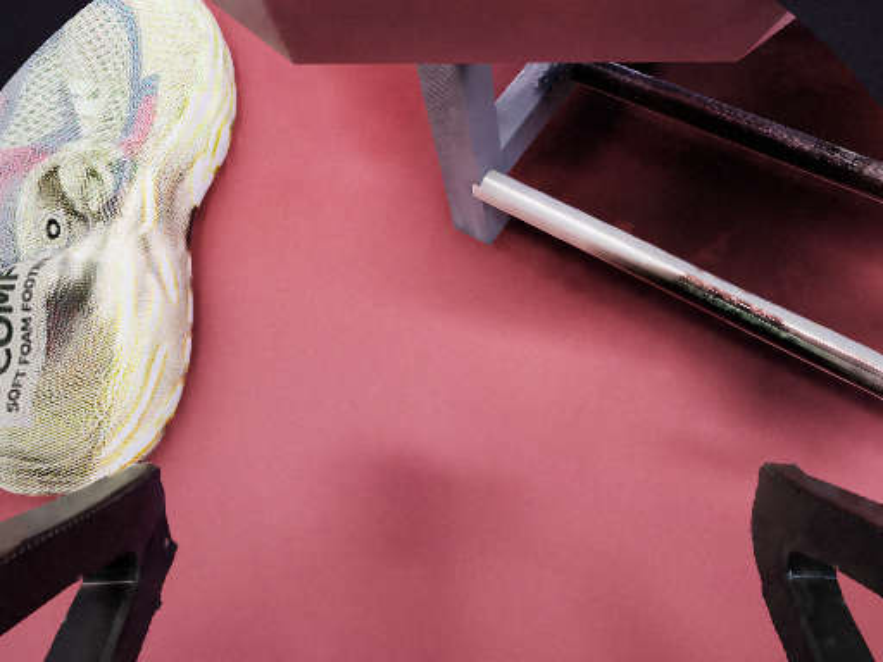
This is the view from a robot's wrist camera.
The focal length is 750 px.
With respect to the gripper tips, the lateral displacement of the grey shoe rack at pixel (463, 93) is 0.3 cm to the right.
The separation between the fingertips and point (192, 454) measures 17.5 cm.
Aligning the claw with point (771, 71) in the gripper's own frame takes 13.2 cm to the right and 4.2 cm up.
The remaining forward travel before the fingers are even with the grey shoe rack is 13.1 cm.
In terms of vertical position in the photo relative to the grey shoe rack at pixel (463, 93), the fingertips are further down.
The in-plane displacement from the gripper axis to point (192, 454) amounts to 9.1 cm to the left and 7.7 cm down.
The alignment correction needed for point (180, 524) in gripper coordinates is 9.1 cm to the left and 9.3 cm down.
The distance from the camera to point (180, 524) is 25.2 cm.
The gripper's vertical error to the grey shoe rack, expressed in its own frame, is 4.5 cm up.
